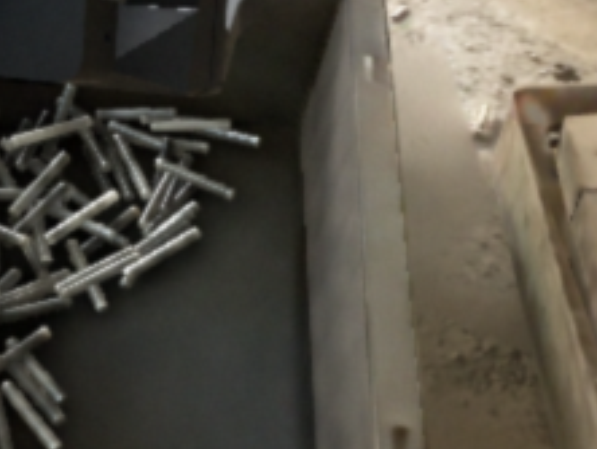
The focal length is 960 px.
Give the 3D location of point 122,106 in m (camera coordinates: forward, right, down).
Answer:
(0.660, -0.120, -0.080)

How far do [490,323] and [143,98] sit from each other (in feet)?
0.901

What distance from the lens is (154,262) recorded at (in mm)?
593

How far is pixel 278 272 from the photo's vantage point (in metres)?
0.600

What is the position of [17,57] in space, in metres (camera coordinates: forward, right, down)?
(0.212, -0.061, -0.036)

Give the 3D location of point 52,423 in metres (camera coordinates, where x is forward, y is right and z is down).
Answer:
(0.539, -0.137, 0.111)

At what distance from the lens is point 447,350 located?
1.884ft

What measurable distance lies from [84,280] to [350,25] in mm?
218

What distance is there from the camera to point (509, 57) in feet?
2.378

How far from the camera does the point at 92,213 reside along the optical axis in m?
0.600

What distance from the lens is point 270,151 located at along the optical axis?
65.9 centimetres

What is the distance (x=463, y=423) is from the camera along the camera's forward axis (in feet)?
1.791

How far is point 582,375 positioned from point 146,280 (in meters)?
0.266

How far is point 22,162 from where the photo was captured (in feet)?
2.050

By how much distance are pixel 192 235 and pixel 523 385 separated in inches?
8.66

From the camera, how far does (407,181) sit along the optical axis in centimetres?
65.3

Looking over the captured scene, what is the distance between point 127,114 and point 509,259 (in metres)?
0.273
